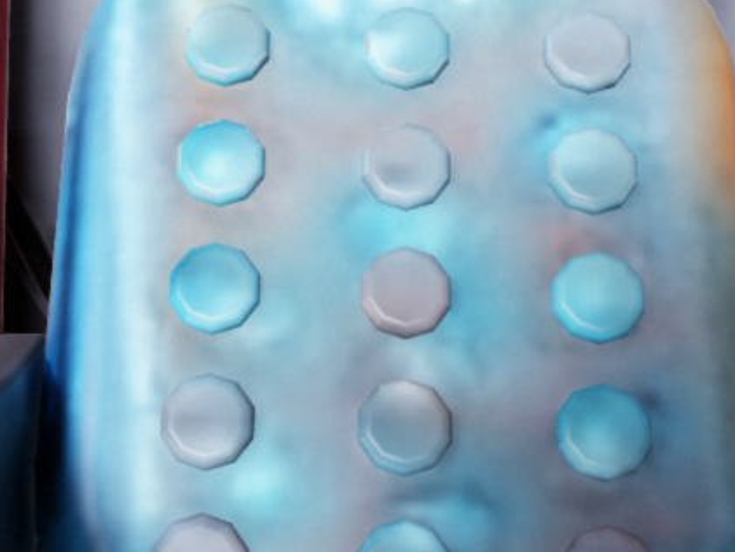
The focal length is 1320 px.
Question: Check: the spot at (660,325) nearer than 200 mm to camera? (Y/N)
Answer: Y.

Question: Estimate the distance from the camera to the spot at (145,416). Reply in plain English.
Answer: The camera is 108 mm from the spot at (145,416).

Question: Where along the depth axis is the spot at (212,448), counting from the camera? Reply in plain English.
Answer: 106 mm or so.

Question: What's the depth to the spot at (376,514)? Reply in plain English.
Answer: The spot at (376,514) sits about 106 mm away.

